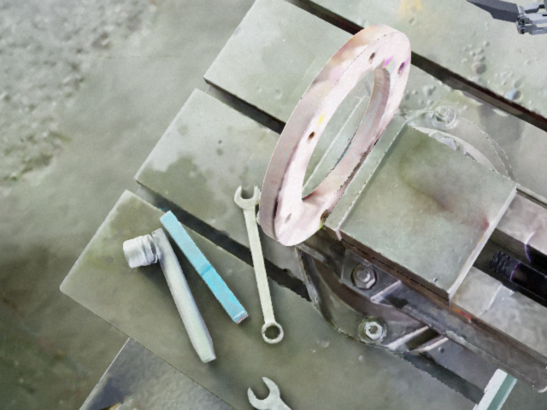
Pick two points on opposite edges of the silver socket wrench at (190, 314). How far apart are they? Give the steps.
Real span ~ 19.4 cm
Edge pixels: (155, 230), (210, 361)
Span in the image = sqrt((210 - 155)**2 + (361 - 230)**2) = 142 px
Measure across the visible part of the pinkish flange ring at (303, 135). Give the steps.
Real span ~ 25.8 cm
Edge pixels: (265, 233), (397, 29)
Span in the image = sqrt((397 - 265)**2 + (233 - 29)**2) = 243 px
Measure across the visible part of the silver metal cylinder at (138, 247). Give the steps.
Real span ~ 3.9 cm
Edge pixels: (136, 237), (143, 265)
Span in the image = sqrt((143 - 136)**2 + (265 - 237)**2) = 29 px
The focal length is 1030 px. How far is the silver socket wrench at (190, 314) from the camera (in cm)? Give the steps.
Depth = focal length * real span / span in the image = 1030 * 19.4 / 142 = 140.7 cm
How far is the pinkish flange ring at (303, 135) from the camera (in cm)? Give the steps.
Depth = focal length * real span / span in the image = 1030 * 25.8 / 243 = 109.4 cm
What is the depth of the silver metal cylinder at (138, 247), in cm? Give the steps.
Depth = focal length * real span / span in the image = 1030 * 3.9 / 29 = 138.5 cm
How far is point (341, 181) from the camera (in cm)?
121.7
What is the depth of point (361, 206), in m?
1.205
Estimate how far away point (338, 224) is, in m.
1.202
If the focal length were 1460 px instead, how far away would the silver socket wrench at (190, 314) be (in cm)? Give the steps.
Depth = focal length * real span / span in the image = 1460 * 19.4 / 142 = 199.5 cm
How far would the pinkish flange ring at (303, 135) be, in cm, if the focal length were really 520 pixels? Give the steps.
Depth = focal length * real span / span in the image = 520 * 25.8 / 243 = 55.2 cm
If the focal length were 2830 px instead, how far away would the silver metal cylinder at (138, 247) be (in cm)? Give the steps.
Depth = focal length * real span / span in the image = 2830 * 3.9 / 29 = 380.6 cm
